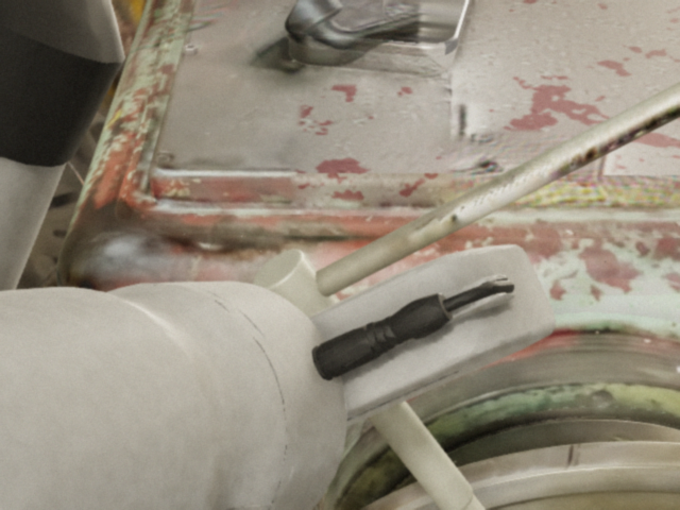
more distant: point (x=202, y=181) or point (x=592, y=53) = point (x=592, y=53)
depth gap point (x=338, y=213) vs point (x=386, y=421) (centimeters) = 22.0
lens-to-point (x=471, y=28) distance (centimeters) = 88.0
closer: point (x=301, y=284) or point (x=323, y=244) = point (x=301, y=284)
